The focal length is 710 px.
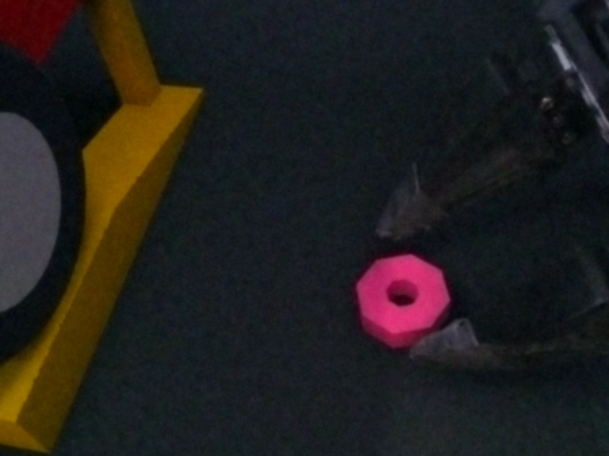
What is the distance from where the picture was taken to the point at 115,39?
324mm

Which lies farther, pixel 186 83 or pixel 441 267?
pixel 186 83

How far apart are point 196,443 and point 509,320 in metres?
0.121

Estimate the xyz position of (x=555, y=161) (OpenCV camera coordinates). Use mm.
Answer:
(99, -26, 279)

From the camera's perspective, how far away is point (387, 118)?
34.6cm

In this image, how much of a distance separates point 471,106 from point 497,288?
2.95 inches

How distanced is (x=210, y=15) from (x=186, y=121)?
0.091 meters

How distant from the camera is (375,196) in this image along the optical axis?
31.8cm

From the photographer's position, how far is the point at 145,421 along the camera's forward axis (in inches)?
10.40

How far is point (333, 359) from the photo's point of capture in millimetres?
271

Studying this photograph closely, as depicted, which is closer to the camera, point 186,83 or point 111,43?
point 111,43

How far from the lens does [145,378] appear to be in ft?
0.903

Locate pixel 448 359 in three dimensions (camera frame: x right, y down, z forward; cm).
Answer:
(5.0, 4.6, 24.4)

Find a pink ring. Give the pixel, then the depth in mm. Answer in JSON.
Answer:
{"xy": [376, 299], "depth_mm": 271}

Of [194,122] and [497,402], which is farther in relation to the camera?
[194,122]

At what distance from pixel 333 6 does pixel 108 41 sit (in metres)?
0.136

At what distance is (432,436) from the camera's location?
0.249 meters

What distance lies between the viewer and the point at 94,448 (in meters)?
0.260
